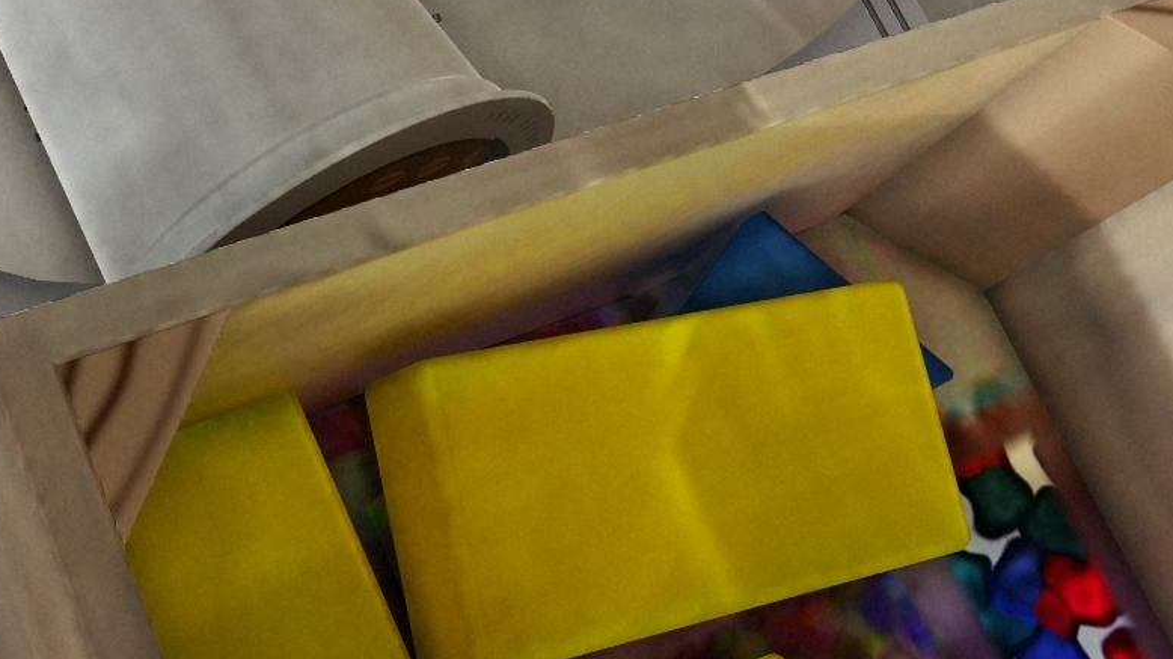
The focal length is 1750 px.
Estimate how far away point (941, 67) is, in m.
0.164
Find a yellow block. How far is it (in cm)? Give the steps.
Position in the image: (656, 459)
Endpoints: (619, 325), (700, 622)
Apparent span = sqrt((700 - 619)^2 + (622 - 325)^2) = 308 px
Actual span: about 2.9 cm
Depth = focal length * actual span / apparent span = 1750 * 2.9 / 308 = 16.5 cm
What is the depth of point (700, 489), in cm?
17.2
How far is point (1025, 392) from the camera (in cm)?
21.7
